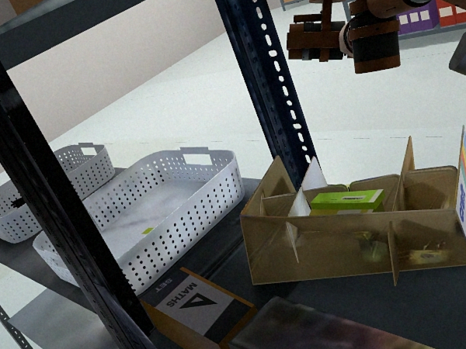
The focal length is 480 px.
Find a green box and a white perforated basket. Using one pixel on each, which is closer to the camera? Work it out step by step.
Green box: at (349, 197), depth ≈ 55.6 cm
White perforated basket: at (162, 224), depth ≈ 69.4 cm
Depths: 55.6 < 69.4
Closer to the camera: green box
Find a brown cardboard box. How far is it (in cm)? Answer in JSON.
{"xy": [283, 249], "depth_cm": 56.9}
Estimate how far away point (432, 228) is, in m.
0.469
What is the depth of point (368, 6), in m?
0.677
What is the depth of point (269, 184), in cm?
67.0
